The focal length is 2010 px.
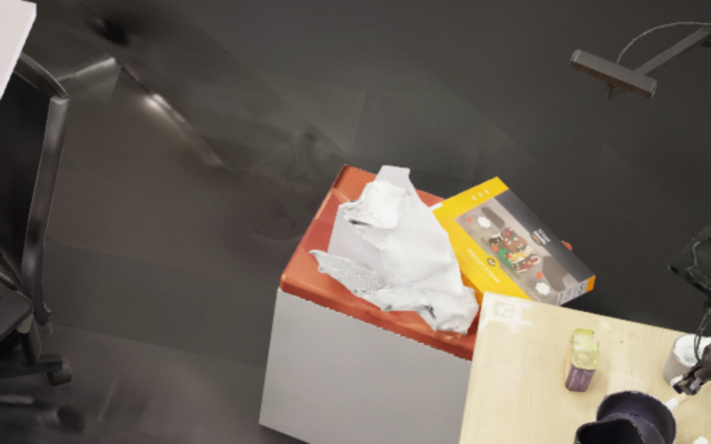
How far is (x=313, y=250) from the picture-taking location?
13.981 feet

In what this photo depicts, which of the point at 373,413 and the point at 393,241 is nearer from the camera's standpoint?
the point at 393,241

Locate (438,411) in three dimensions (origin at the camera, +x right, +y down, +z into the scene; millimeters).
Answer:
(186, 425, 4503)

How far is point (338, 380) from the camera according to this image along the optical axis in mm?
4558

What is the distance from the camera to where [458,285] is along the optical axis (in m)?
4.319

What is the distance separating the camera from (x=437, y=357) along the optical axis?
4.379m

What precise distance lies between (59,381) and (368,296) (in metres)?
0.915

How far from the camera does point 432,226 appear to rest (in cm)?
424.5

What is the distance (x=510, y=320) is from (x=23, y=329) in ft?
3.317

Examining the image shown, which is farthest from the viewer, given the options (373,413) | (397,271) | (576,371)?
(373,413)

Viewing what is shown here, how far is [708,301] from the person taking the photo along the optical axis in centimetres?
429.8

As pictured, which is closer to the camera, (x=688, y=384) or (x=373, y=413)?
(x=688, y=384)

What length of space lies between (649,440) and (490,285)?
58.3cm

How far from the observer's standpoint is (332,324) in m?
4.432

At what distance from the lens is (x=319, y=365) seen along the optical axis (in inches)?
179.05

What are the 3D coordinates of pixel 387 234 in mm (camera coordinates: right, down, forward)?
(66, 27, 4185)

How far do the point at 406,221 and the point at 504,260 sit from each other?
0.329 metres
